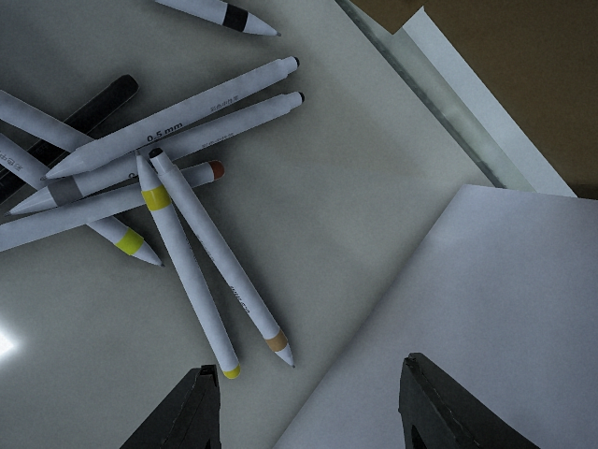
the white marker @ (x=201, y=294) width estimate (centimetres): 1.0
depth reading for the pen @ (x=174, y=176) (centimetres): 19.4
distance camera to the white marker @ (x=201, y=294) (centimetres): 21.5
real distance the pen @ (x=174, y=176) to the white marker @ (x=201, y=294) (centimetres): 5.8
